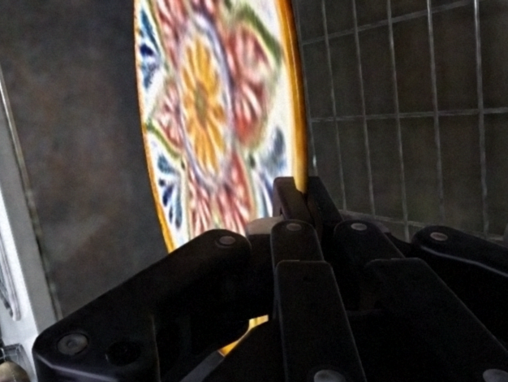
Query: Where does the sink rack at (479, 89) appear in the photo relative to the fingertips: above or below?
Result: In the photo, the sink rack at (479, 89) is above the fingertips.
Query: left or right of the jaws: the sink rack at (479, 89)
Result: Right, judging by the image.
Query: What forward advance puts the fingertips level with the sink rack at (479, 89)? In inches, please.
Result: 4.4 in in the pointing direction.
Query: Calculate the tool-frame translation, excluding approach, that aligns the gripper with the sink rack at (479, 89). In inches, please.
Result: Go 4.7 in to the right and 0.6 in up.
